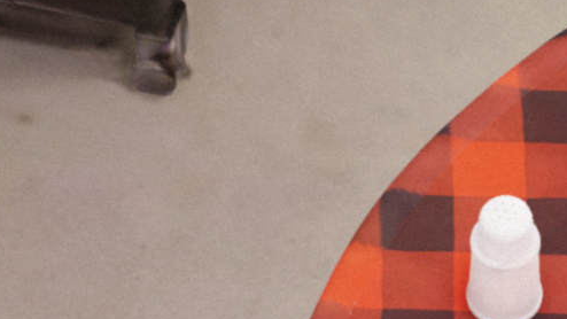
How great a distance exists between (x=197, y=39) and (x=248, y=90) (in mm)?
89

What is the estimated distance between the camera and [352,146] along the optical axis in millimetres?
2406

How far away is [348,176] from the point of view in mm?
2383

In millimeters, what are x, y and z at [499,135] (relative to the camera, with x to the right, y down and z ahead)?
(127, -14, 1441)

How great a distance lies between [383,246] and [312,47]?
111.0cm

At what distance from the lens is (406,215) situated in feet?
4.618

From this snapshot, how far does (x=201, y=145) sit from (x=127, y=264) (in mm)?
159

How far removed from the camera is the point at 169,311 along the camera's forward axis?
229.2 cm

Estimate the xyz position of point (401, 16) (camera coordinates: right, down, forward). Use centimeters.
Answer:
(12.0, -14.6, 251.2)

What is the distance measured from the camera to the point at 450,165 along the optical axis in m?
1.429

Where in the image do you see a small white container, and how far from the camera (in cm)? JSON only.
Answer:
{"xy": [495, 285], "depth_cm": 133.0}

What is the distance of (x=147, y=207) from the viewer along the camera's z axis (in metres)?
2.373

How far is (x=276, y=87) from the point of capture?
96.88 inches

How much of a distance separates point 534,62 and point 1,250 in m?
0.981

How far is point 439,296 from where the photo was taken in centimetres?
137.0
